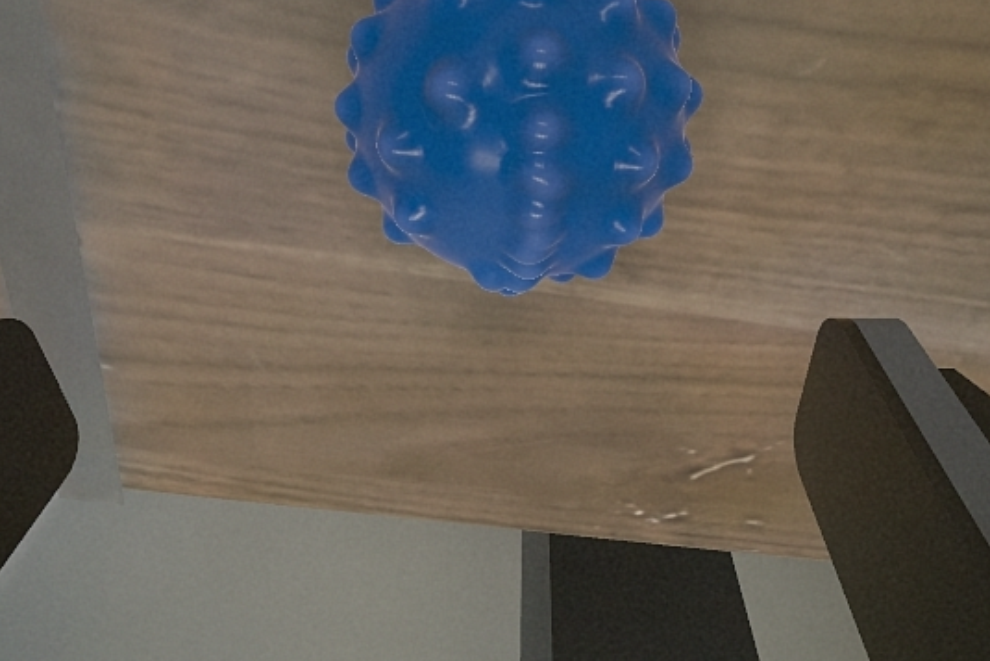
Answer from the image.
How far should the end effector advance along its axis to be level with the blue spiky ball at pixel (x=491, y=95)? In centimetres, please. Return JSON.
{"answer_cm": 2.8}
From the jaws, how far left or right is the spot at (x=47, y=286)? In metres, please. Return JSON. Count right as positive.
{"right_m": -0.113}
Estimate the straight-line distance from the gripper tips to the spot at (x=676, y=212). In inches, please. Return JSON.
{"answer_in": 4.0}
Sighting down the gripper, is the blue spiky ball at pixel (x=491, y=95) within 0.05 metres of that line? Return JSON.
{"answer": true}
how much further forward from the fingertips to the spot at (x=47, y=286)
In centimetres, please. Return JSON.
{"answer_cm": 8.3}
